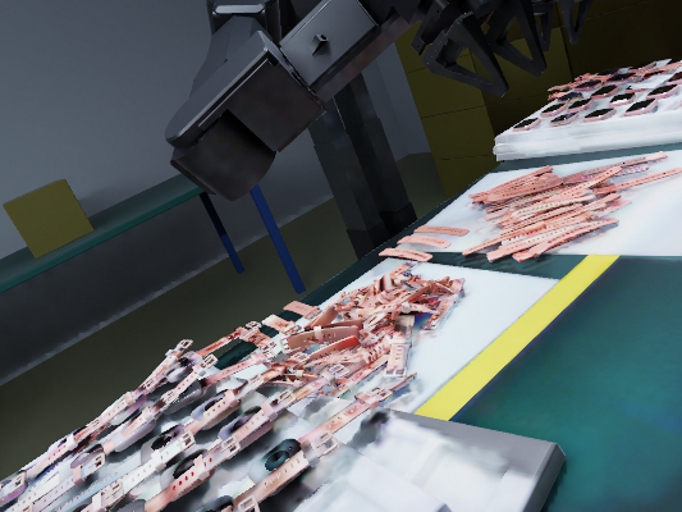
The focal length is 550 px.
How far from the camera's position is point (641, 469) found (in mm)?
331

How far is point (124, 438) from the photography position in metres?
0.515

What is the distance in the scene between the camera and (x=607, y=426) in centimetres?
36.9

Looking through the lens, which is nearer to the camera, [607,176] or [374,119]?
[607,176]

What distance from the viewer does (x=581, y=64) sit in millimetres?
2107

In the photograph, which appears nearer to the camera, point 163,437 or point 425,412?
point 425,412

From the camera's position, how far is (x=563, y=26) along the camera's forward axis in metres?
2.087

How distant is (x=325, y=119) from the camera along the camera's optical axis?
3.712 feet

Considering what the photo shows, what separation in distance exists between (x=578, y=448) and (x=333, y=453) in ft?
0.547

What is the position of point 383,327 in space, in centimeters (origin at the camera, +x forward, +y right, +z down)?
(57.6, 4.4, 7.4)

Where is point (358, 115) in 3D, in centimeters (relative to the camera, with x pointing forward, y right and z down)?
(119.1, 3.8, -30.3)

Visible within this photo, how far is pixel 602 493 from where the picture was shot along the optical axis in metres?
0.326

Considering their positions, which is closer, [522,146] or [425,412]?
[425,412]

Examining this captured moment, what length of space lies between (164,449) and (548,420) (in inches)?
12.13

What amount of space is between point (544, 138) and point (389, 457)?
684 mm

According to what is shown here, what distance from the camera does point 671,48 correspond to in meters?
1.849

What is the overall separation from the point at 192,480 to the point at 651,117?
74.8 cm
